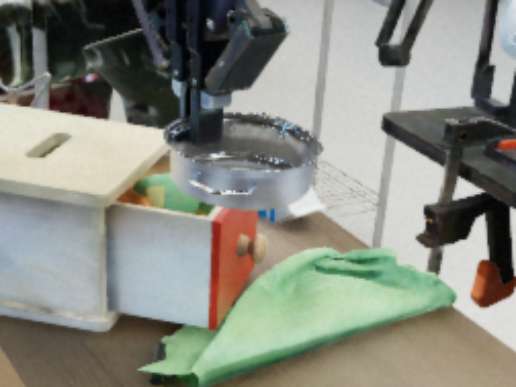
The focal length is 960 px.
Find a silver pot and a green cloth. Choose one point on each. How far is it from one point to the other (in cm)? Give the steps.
Silver pot: at (250, 154), depth ~ 65.8 cm
Green cloth: at (285, 312), depth ~ 74.7 cm
Gap across the image ~ 10.9 cm
Depth gap = 74.7 - 65.8 = 8.9 cm
Total distance = sqrt(gap across the image**2 + depth gap**2) = sqrt(10.9**2 + 8.9**2) = 14.1 cm
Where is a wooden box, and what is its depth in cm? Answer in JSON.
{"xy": [9, 195], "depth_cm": 67.3}
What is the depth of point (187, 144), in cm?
63.1
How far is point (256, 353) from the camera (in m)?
0.679
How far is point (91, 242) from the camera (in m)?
0.682
